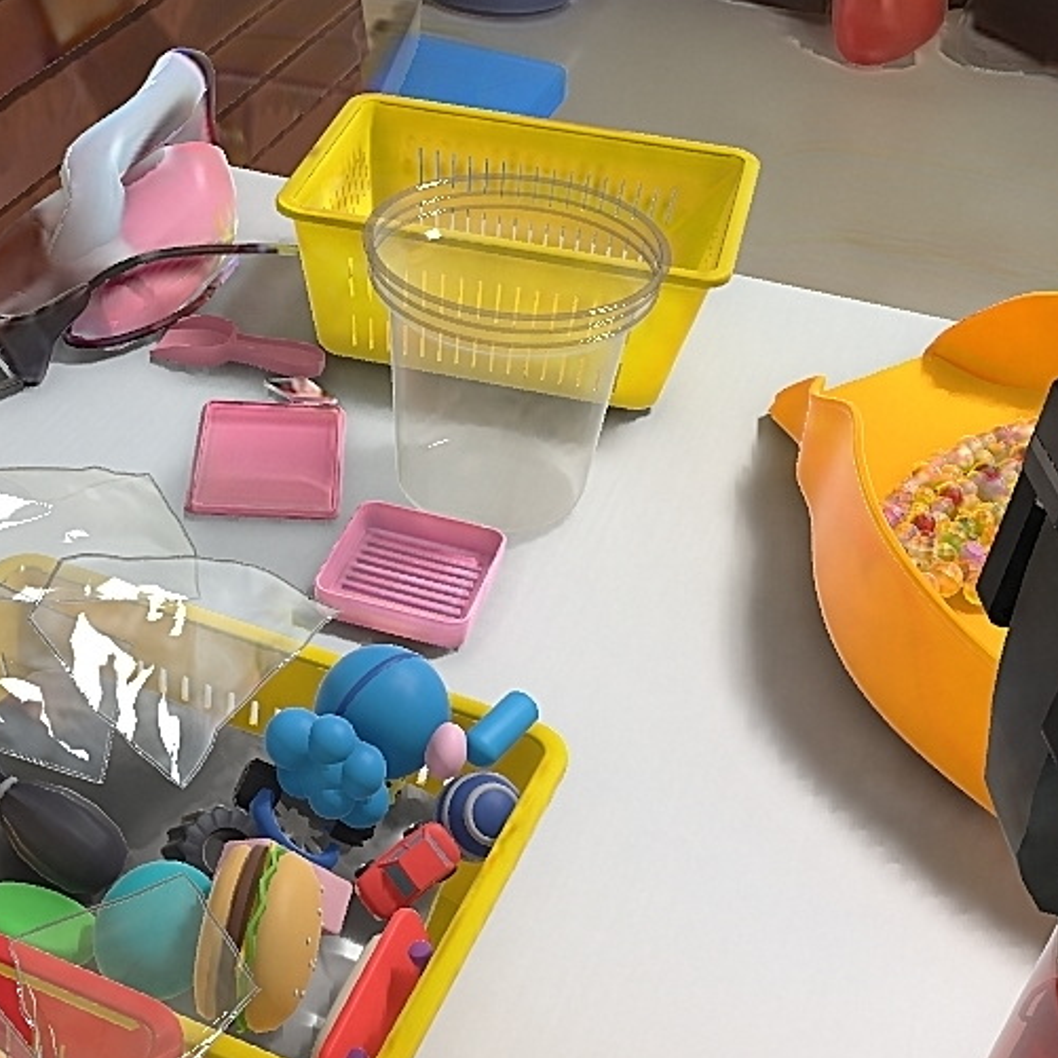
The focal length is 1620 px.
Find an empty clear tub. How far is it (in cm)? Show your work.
Pixel: (562, 305)
Edges: (382, 301), (612, 389)
Span in the image = √((612 − 382)² + (389 − 301)²) = 246 px
Physical span ≈ 7.6 cm
Distance from the camera = focal length × physical span ÷ span in the image = 1620 × 7.6 ÷ 246 = 50.0 cm
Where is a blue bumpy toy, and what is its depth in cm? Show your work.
Pixel: (319, 750)
Edges: (272, 716), (382, 817)
Span in the image = √((382 − 272)² + (817 − 716)²) = 149 px
Physical span ≈ 3.3 cm
Distance from the camera = focal length × physical span ÷ span in the image = 1620 × 3.3 ÷ 149 = 35.9 cm
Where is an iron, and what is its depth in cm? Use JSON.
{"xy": [110, 169], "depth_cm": 59.5}
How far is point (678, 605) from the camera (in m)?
0.50
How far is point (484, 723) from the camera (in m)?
0.36
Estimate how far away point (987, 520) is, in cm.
51.5
